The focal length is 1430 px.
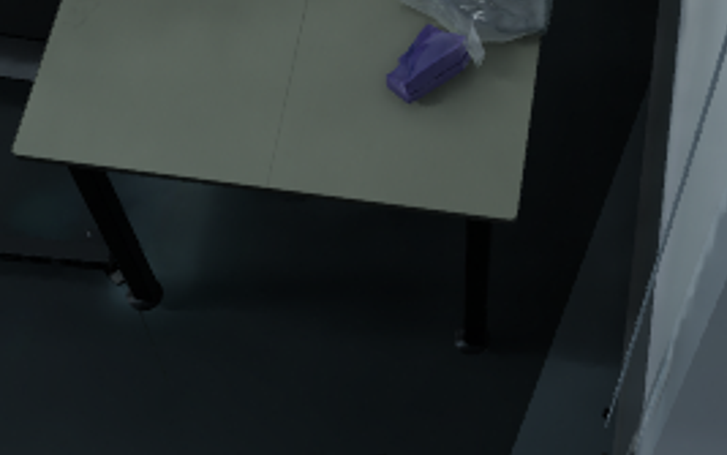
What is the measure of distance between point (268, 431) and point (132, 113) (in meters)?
0.835

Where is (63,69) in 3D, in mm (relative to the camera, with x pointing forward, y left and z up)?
(2367, 484, 258)

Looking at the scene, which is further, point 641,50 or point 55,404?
point 641,50

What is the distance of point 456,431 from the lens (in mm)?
2866

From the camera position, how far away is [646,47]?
10.566ft

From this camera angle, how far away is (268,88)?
7.649 ft

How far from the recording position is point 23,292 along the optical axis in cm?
305.0

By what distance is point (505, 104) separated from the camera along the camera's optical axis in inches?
90.33

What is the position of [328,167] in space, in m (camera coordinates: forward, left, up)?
(2.264, 0.055, 0.095)

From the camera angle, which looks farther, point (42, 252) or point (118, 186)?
point (118, 186)

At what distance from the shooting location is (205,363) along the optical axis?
2.959 m

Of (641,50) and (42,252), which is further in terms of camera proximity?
(641,50)

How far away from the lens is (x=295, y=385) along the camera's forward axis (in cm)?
292.8

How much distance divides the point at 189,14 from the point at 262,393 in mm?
868

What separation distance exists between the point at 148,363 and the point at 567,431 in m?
0.856

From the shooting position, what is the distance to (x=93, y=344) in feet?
9.815

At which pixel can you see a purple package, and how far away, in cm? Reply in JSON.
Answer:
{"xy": [439, 58], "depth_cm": 225.7}

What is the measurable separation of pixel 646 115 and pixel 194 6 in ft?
3.878
